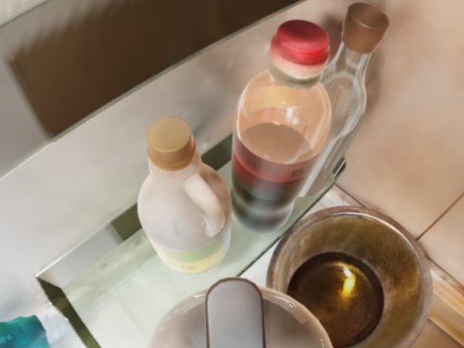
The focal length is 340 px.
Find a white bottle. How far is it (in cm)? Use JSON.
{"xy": [172, 201], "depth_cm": 23.8}
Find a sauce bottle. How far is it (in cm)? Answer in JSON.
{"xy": [274, 114], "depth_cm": 21.3}
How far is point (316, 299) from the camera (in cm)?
39.5
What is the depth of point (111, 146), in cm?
27.3
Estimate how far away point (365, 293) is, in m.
0.40
